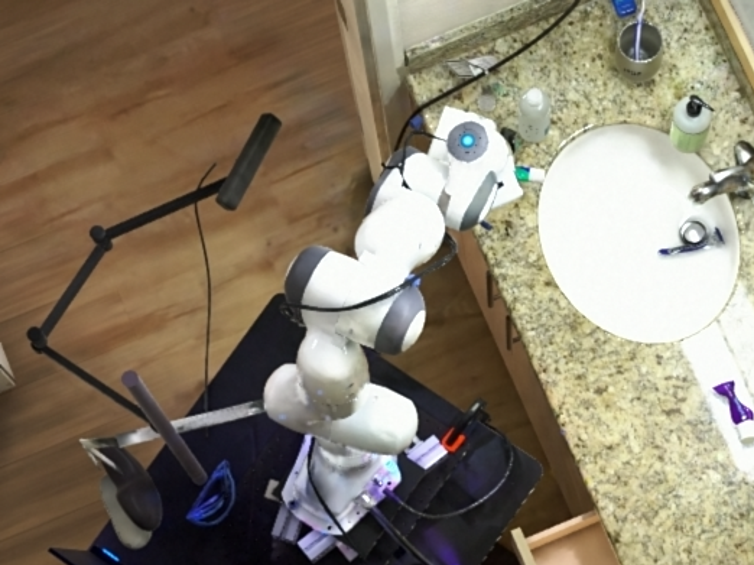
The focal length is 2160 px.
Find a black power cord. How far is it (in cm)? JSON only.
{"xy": [481, 74], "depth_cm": 383.9}
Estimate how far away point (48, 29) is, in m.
4.865
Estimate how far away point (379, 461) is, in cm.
373.8
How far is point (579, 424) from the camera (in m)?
3.783
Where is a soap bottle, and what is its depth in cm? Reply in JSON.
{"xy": [685, 130], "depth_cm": 377.8}
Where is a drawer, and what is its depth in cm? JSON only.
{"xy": [582, 561], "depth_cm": 387.2}
